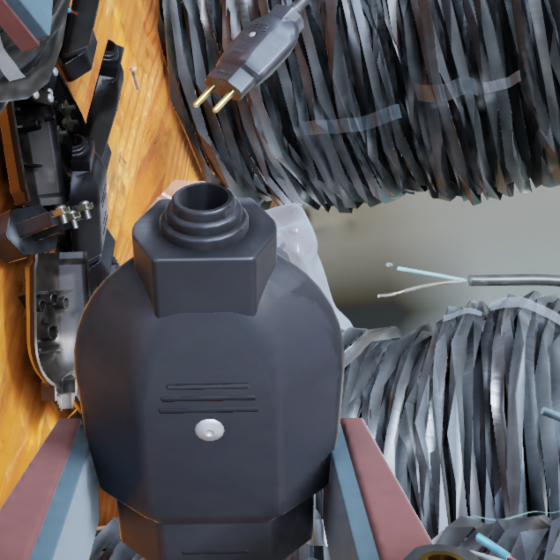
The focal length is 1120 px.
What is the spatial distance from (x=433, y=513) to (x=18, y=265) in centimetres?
26.2

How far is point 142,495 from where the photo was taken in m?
0.19

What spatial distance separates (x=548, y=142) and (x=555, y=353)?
0.19m

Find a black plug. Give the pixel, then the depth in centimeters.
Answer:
[222, 340], 17.3 centimeters

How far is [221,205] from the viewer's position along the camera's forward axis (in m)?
0.17

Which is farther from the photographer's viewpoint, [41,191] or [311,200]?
[311,200]

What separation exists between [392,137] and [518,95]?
95 mm

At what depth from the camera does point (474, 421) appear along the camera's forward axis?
25.47 inches

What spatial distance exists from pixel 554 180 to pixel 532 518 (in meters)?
0.44

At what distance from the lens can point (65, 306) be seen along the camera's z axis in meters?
0.54

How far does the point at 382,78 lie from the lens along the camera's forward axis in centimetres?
77.7

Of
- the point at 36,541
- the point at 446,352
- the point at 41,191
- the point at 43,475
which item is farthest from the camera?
the point at 446,352

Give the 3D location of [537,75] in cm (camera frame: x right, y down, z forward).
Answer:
(16.9, -13.5, 74.3)

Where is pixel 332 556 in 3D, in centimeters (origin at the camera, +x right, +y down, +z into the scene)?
(0.9, 4.7, 19.4)

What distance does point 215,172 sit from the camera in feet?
2.88

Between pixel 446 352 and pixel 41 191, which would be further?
pixel 446 352

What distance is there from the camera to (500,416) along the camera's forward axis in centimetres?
62.7

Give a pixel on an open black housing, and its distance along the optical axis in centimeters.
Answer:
[54, 349], 53.6 centimeters

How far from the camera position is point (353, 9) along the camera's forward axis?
2.499 feet
